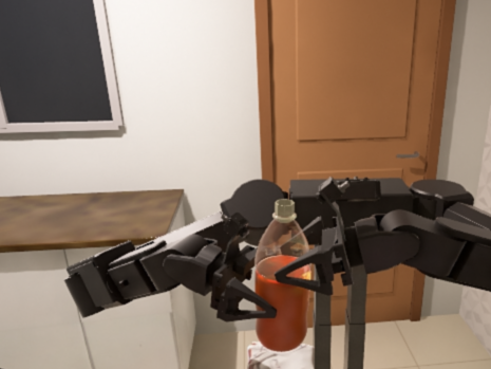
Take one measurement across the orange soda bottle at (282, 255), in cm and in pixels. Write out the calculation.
Physical span: about 22.9 cm
Edge pixels: (282, 198), (282, 352)
Apparent span = 352 - 198 = 154 px
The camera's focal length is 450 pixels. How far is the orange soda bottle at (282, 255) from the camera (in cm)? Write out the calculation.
Depth = focal length * physical span / apparent span = 450 * 22.9 / 154 = 66.9 cm
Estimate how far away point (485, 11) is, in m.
2.111
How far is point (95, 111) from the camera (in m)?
2.047
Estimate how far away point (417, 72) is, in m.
2.158
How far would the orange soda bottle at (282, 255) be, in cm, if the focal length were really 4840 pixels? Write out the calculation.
Depth = focal length * physical span / apparent span = 4840 * 22.9 / 154 = 719.7 cm
